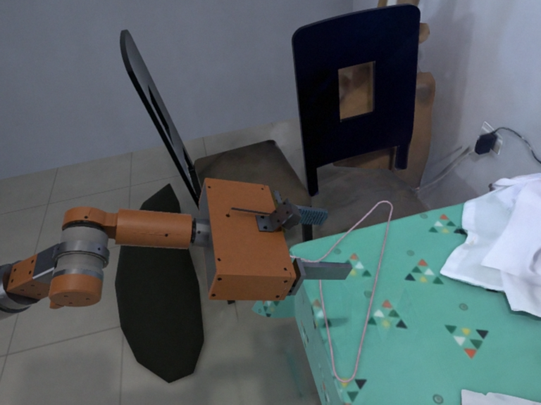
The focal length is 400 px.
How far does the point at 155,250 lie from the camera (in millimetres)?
1747

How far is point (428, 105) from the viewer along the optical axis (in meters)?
1.604

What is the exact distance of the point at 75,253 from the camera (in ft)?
1.270

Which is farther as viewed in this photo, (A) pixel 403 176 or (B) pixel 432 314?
(A) pixel 403 176

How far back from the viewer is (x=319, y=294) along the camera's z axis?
0.742 metres

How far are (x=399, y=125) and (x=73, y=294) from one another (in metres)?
1.284

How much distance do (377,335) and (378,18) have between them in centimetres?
94.6

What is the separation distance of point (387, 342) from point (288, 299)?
1.077 feet

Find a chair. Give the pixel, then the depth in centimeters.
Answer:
[254, 167], 165.0 centimeters

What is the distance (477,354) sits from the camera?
0.635 m

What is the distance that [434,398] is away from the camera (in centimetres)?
59.4

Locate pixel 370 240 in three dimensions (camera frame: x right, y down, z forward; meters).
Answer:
(0.204, 0.077, 0.825)

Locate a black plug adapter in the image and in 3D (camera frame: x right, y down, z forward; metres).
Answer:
[486,144], at (0.766, -0.206, 1.429)

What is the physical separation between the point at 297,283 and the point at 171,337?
1248 millimetres

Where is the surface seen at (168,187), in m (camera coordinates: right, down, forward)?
(-0.514, -0.076, 2.019)

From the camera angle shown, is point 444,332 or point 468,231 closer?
point 444,332

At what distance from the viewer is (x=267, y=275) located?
0.421 m

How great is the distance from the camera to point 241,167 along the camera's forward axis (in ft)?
5.440

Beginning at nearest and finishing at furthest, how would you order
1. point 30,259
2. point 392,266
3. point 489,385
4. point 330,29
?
point 30,259 → point 489,385 → point 392,266 → point 330,29
